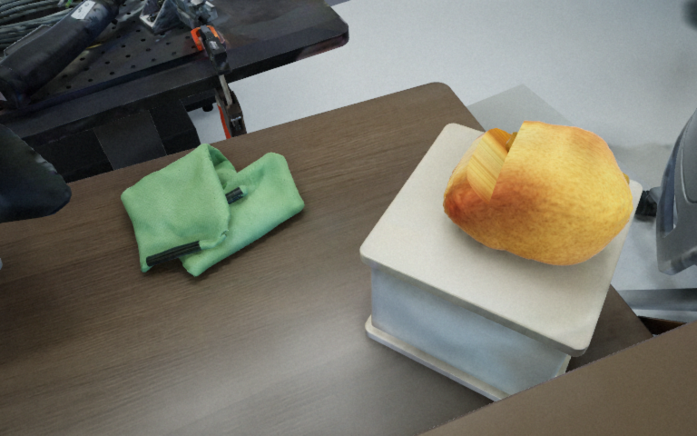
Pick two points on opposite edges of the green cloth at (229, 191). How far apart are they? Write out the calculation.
Real size ~ 15.6 cm
Opposite edges: (137, 245), (285, 160)
Apparent size = sqrt((285 - 137)**2 + (245 - 160)**2) = 171 px
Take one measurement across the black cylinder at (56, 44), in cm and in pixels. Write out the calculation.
Real size ~ 5.4 cm
Opposite edges: (39, 26), (72, 61)
Apparent size = sqrt((72 - 39)**2 + (61 - 26)**2) = 48 px
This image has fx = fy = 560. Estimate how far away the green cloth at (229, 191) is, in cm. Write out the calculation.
Depth = focal length * real size / apparent size = 560 * 15.6 / 171 = 51.1 cm
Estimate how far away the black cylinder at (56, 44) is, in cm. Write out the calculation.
Depth = focal length * real size / apparent size = 560 * 5.4 / 48 = 63.0 cm
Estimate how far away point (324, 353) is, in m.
0.445
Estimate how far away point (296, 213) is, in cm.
53.1
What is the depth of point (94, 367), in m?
0.445
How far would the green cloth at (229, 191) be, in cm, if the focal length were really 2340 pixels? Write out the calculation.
Depth = focal length * real size / apparent size = 2340 * 15.6 / 171 = 213.5 cm
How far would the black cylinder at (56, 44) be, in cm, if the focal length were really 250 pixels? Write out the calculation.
Depth = focal length * real size / apparent size = 250 * 5.4 / 48 = 28.1 cm
